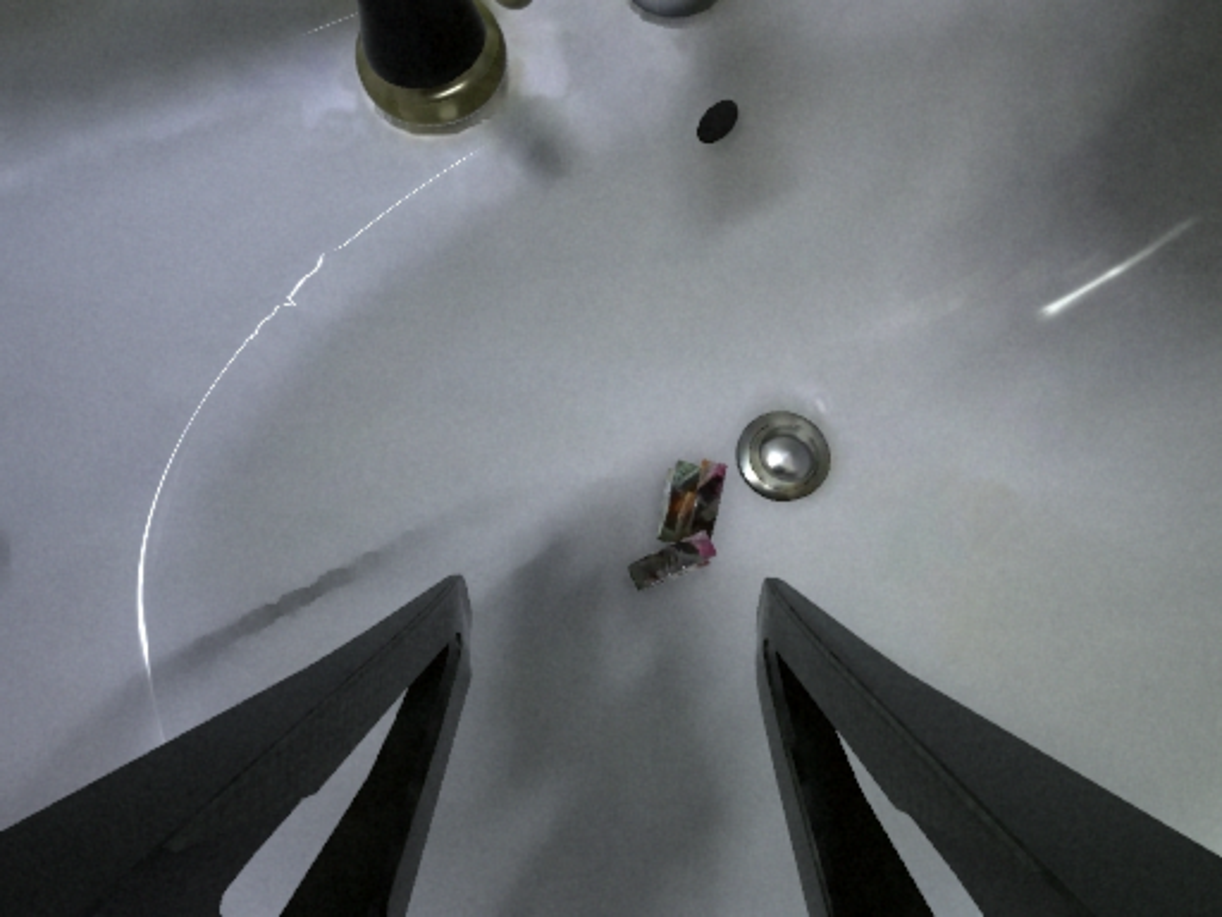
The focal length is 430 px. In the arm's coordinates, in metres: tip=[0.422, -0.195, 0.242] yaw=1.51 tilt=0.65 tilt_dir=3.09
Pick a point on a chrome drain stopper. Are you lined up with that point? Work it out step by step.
Chrome drain stopper: pixel (798, 452)
Going straight down, the gripper lands at: (618, 558)
Gap right in the image: about 0.117 m
Gap up in the image: about 0.069 m
Image right, in the arm's axes = (cos(yaw), sin(yaw)) = (cos(1.51), sin(1.51)) = (0.061, 0.998)
Image up, in the arm's axes = (-sin(yaw), cos(yaw)) = (-0.998, 0.061)
Move = gap right * image right + gap up * image up = 0.117 * (0.061, 0.998) + 0.069 * (-0.998, 0.061) = (-0.062, 0.121) m
Target = tip + move = (0.422, -0.195) + (-0.062, 0.121) = (0.360, -0.074) m
Distance to move = sqrt((-0.062)^2 + 0.121^2) = 0.136 m
Lined up (within 0.02 m)? 0.136 >= 0.02, so no
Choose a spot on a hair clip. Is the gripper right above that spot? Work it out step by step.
Hair clip: pixel (712, 481)
Going straight down, the gripper lands at: (618, 558)
Gap right in the image: about 0.059 m
Gap up in the image: about 0.049 m
Image right, in the arm's axes = (cos(yaw), sin(yaw)) = (cos(1.51), sin(1.51)) = (0.061, 0.998)
Image up, in the arm's axes = (-sin(yaw), cos(yaw)) = (-0.998, 0.061)
Move = gap right * image right + gap up * image up = 0.059 * (0.061, 0.998) + 0.049 * (-0.998, 0.061) = (-0.045, 0.062) m
Target = tip + move = (0.422, -0.195) + (-0.045, 0.062) = (0.377, -0.133) m
Distance to move = sqrt((-0.045)^2 + 0.062^2) = 0.077 m
Lined up (within 0.02 m)? 0.077 >= 0.02, so no
